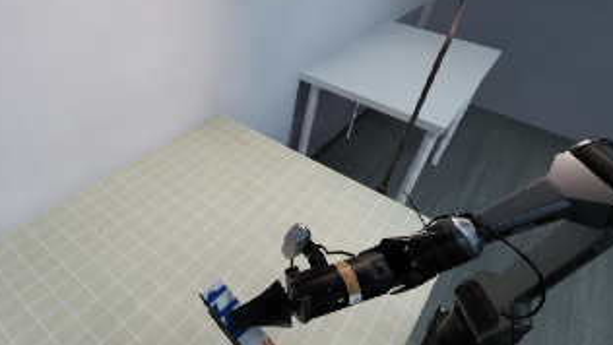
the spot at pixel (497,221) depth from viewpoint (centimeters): 48.4
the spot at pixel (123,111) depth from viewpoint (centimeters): 82.8
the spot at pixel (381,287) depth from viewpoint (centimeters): 49.8
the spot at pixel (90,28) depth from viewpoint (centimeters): 65.8
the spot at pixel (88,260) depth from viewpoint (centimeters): 69.1
